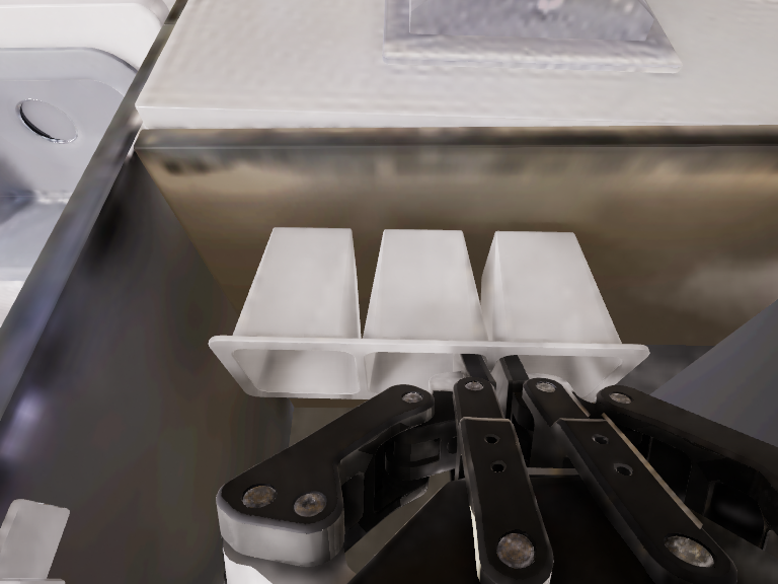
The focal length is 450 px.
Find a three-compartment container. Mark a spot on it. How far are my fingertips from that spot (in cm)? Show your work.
Where the fingertips would meet: at (478, 359), depth ≈ 16.9 cm
Three-compartment container: at (571, 336), depth ≈ 14.3 cm
Ahead = object depth − fingertip depth = 14.3 − 16.9 = -2.6 cm
Right of the fingertips ≈ 2.5 cm
Down from the fingertips ≈ -1.1 cm
Distance = √(ahead² + right² + down²) = √((-2.6)² + 2.5² + (-1.1)²) = 3.8 cm
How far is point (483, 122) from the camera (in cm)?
15.4
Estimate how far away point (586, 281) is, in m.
0.157
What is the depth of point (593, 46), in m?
0.171
